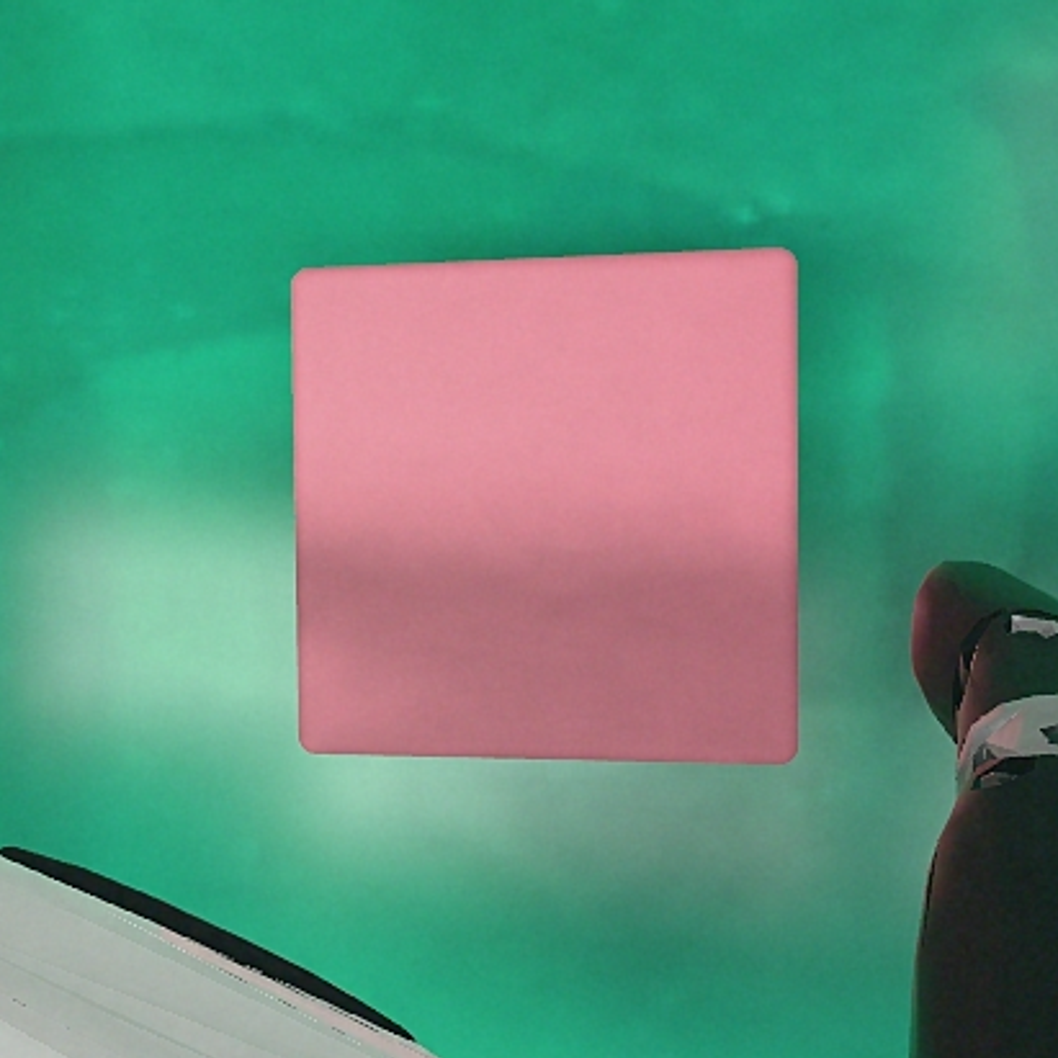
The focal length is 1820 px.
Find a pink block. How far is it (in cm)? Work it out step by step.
Pixel: (444, 428)
Opposite edges: (544, 257), (544, 759)
Apparent size = 759 - 257 = 502 px
Real size: about 5.8 cm
Depth = focal length * real size / apparent size = 1820 * 5.8 / 502 = 21.0 cm
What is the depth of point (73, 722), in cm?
29.0
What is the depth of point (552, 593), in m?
0.212
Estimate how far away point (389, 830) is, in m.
0.278
